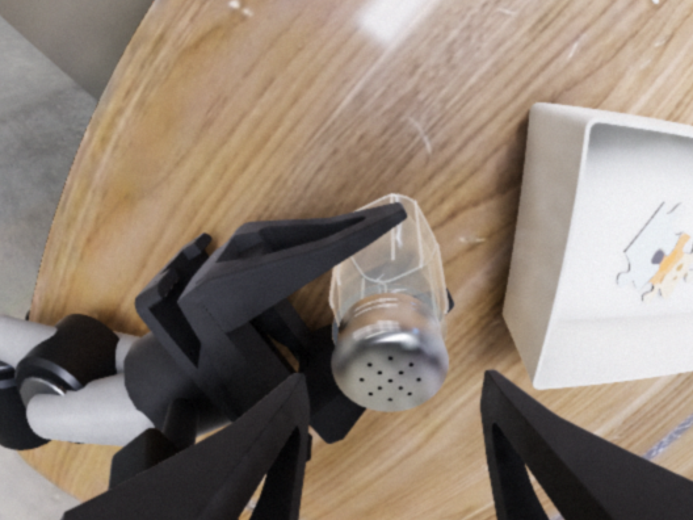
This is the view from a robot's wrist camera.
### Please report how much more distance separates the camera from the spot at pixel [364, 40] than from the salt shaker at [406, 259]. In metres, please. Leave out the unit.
0.027

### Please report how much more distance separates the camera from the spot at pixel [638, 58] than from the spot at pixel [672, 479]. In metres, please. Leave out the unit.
0.110

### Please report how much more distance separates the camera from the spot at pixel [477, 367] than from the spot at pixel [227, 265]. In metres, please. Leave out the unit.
0.091

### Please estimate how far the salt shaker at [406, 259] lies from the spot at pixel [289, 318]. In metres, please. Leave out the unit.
0.085

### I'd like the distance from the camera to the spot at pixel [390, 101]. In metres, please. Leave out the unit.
0.177

